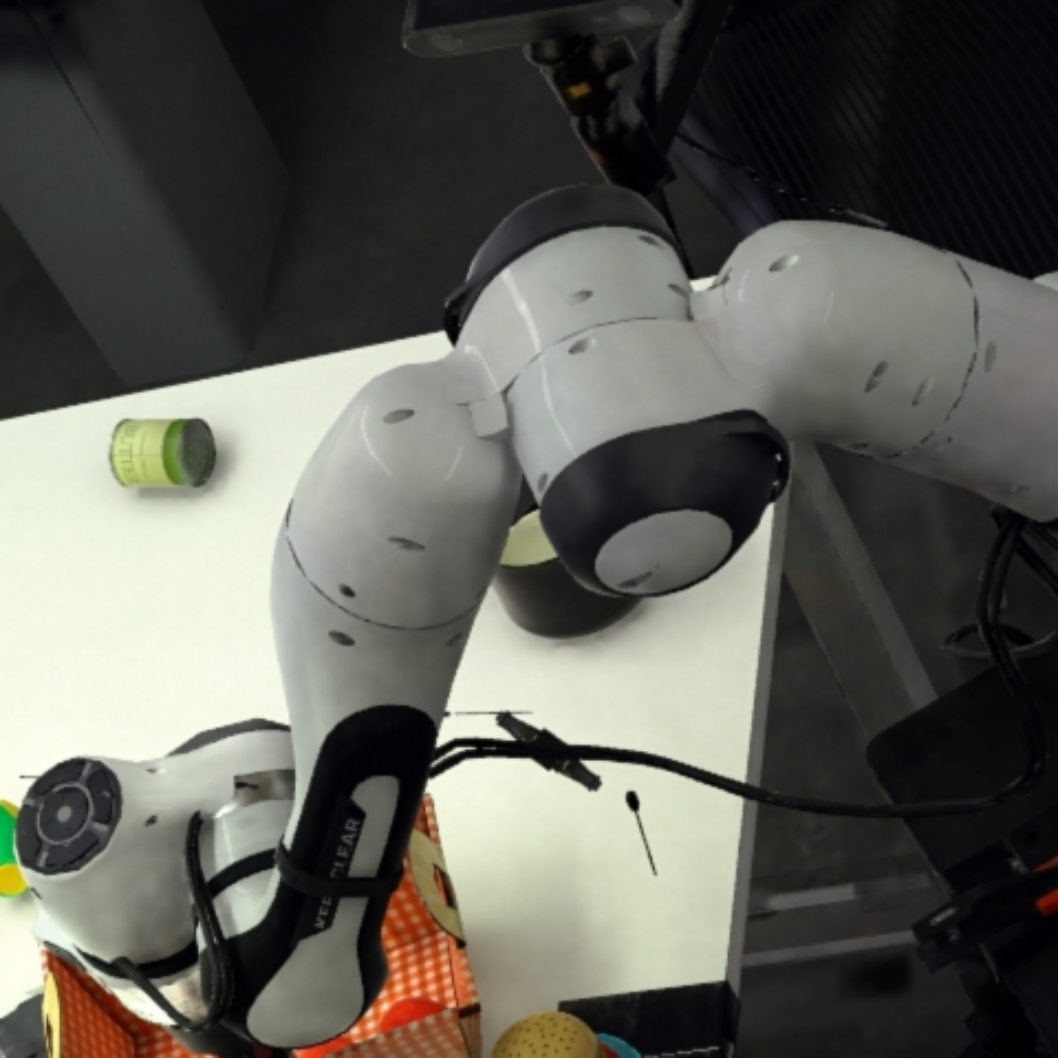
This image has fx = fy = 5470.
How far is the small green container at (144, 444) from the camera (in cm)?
373.2
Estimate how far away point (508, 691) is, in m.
3.48
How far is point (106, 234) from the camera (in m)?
4.93
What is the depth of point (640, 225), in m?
2.71
